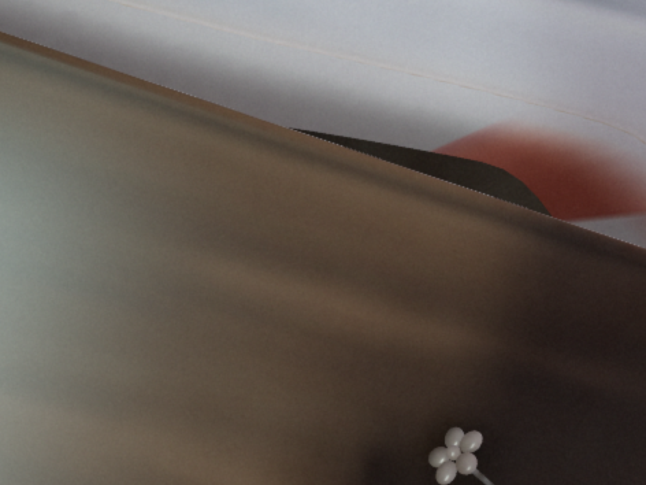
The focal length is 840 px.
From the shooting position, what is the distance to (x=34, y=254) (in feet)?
0.45

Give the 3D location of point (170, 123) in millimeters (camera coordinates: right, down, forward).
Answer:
(-25, -19, 140)

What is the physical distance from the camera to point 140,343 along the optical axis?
0.454 ft

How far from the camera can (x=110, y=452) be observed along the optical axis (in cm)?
13.8

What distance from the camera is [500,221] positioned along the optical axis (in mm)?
148

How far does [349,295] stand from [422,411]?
0.080 feet

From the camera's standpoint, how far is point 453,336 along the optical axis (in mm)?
146

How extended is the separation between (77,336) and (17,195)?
24 millimetres

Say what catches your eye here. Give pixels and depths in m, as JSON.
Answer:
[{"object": "flower stud earring", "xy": [456, 443], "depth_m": 0.142}]

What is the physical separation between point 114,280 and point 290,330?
0.03 meters

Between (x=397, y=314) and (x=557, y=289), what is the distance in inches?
1.18

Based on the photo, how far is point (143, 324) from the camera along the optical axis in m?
0.14

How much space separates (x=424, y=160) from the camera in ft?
2.98

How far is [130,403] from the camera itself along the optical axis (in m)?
0.14

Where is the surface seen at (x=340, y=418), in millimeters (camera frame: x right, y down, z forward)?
(3, 30, 143)
